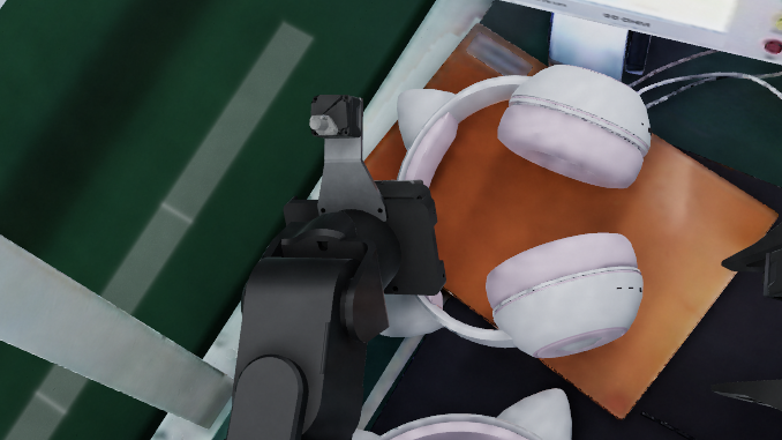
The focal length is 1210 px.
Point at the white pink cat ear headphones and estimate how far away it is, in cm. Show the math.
Pixel: (564, 136)
Opposite edges: (399, 126), (650, 126)
Apparent size = 650 - 399 = 251 px
True size: about 17.7 cm
Depth = focal length * true size / apparent size = 1210 * 17.7 / 251 = 85.3 cm
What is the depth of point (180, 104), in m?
0.99
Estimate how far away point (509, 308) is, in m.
0.79
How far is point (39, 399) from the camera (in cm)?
95.0
